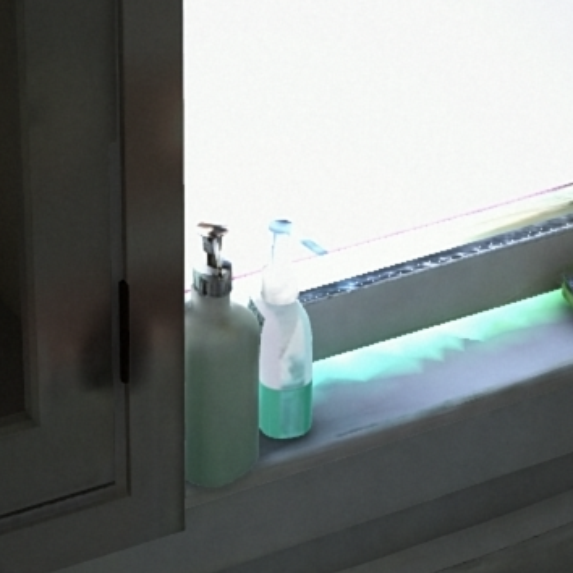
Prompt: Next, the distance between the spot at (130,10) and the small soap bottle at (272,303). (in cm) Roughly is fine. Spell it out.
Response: Sixty-one centimetres

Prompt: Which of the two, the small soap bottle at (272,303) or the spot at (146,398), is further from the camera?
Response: The small soap bottle at (272,303)

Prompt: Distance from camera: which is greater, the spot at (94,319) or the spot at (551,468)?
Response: The spot at (551,468)

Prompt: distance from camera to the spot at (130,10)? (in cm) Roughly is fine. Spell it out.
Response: One hundred twenty-three centimetres

